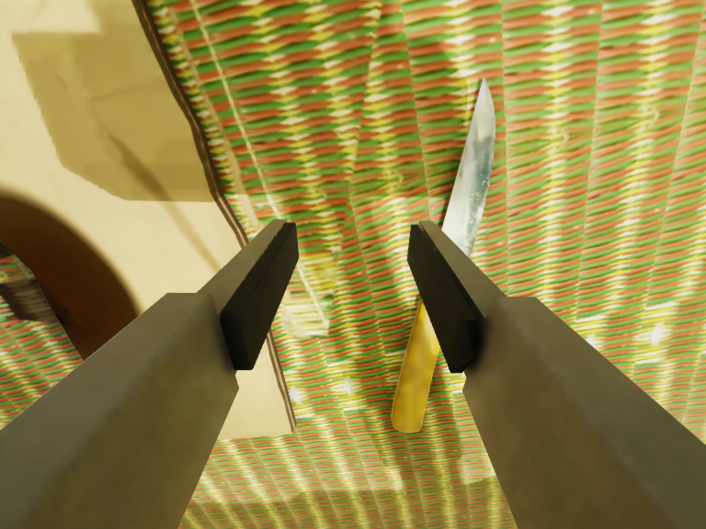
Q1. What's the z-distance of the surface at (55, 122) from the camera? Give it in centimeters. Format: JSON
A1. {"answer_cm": 11.2}

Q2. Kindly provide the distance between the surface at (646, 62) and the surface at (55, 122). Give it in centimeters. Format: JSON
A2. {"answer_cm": 25.0}

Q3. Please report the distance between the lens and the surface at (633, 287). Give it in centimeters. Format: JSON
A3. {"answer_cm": 14.6}

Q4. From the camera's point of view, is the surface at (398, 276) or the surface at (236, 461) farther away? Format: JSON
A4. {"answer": "surface at (236, 461)"}

